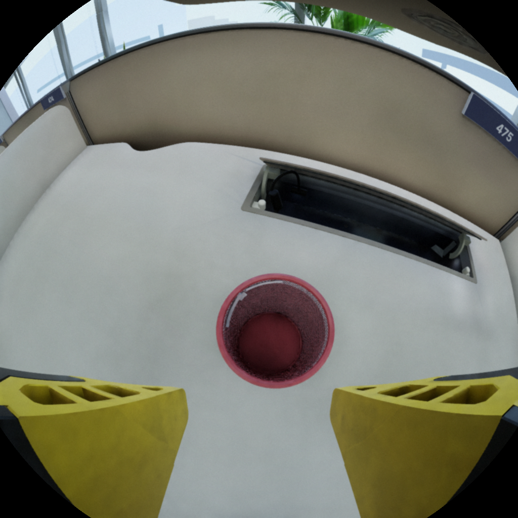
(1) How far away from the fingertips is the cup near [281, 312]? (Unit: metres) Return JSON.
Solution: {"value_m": 0.189}
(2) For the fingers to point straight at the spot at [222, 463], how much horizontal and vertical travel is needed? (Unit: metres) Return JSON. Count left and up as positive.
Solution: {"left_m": 0.042, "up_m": -0.176}
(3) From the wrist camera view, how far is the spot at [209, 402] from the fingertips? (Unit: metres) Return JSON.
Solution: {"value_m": 0.189}
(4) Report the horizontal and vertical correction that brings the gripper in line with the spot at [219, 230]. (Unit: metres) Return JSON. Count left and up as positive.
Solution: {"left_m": 0.060, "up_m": 0.115}
